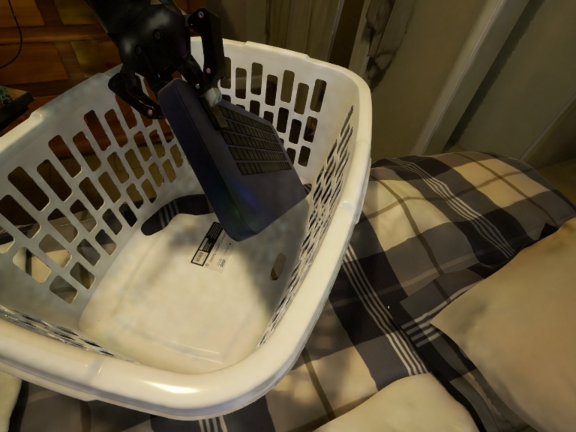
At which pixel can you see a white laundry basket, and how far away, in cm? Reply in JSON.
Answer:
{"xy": [149, 306], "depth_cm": 50.3}

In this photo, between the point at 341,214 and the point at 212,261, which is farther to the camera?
the point at 212,261

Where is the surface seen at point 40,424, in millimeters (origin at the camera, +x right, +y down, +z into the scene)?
(-303, 256, 381)

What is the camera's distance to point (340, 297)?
0.558 meters

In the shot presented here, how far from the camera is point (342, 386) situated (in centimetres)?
45.3

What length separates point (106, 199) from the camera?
510 millimetres

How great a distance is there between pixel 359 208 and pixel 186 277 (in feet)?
1.098

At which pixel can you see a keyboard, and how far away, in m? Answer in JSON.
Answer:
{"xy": [244, 192], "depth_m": 0.322}

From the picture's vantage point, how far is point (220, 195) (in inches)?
11.36

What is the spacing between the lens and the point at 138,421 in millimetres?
402

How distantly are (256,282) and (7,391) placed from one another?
1.138ft

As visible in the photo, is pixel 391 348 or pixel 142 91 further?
pixel 391 348

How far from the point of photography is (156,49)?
0.306m

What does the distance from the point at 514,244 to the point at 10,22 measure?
183.0 centimetres

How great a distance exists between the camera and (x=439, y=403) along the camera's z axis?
43.4 cm

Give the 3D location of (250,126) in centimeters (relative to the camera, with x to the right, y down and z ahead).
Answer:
(-5.6, -13.4, 46.4)

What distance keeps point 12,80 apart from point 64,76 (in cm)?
19.6

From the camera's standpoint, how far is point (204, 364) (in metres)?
0.459

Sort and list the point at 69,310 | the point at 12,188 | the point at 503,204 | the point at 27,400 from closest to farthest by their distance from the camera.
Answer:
the point at 12,188 → the point at 27,400 → the point at 69,310 → the point at 503,204
